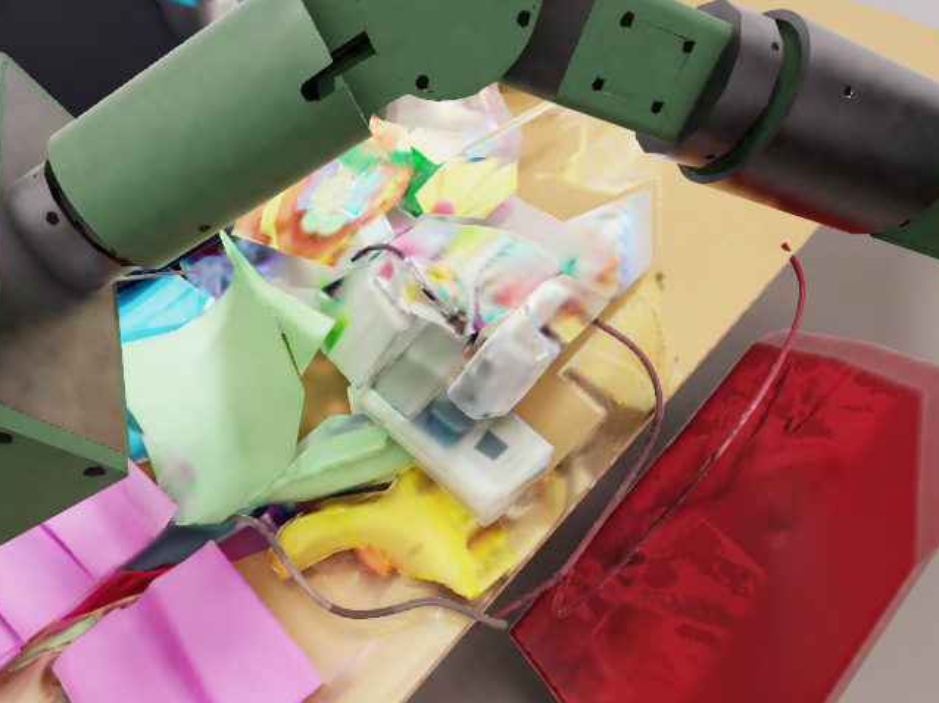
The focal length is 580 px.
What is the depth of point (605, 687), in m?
0.751
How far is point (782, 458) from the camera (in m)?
0.879
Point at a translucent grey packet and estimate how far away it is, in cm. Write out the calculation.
Position in the image: (551, 300)
Edge pixels: (500, 323), (547, 366)
Apparent size = sqrt((547 - 500)**2 + (366 - 323)**2) = 64 px
Actual size ~ 4.1 cm
Depth = focal length * actual size / apparent size = 580 * 4.1 / 64 = 37.2 cm
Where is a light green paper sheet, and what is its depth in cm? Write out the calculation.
Position in the image: (247, 396)
Edge pixels: (145, 447), (319, 347)
Apparent size = sqrt((319 - 145)**2 + (447 - 347)**2) = 201 px
Actual size ~ 14.5 cm
Depth = focal length * actual size / apparent size = 580 * 14.5 / 201 = 41.8 cm
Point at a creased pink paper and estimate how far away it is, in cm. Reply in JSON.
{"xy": [209, 683], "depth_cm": 32.5}
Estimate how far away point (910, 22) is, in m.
0.720
